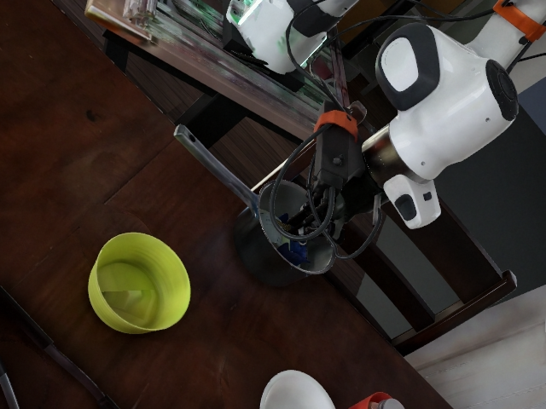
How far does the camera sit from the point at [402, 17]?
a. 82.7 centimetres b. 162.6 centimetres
a
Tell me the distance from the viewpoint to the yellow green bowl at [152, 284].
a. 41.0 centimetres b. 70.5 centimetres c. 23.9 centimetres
b
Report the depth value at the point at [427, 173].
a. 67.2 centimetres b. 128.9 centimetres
a
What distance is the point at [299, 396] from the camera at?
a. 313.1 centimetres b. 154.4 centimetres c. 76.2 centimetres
c
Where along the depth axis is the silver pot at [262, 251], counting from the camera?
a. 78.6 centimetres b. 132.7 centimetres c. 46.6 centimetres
a
